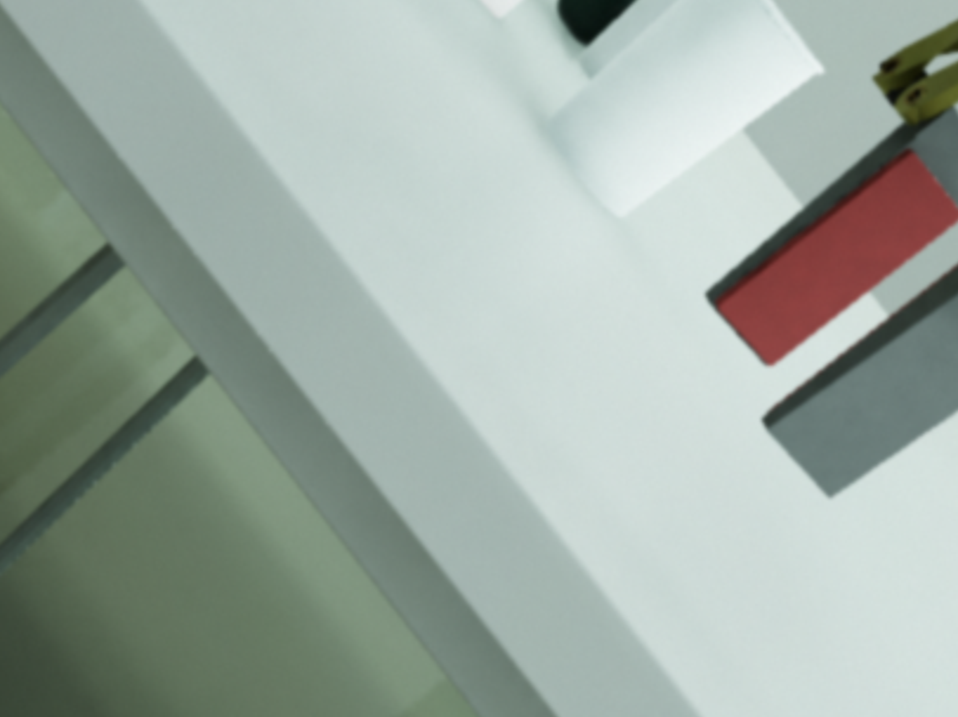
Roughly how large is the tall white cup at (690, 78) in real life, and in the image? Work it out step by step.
True size ≈ 9.2 cm
Edge pixels: (575, 171), (778, 9)
Apparent size = √((778 - 575)² + (171 - 9)²) = 260 px
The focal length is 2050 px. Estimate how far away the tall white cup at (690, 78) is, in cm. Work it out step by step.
Depth = focal length · true size / apparent size = 2050 · 9.2 / 260 = 72.5 cm
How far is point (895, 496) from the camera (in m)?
0.887
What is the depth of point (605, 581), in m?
0.420
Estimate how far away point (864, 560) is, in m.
0.708
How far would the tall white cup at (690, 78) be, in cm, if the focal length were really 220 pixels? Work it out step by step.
Depth = focal length · true size / apparent size = 220 · 9.2 / 260 = 7.8 cm
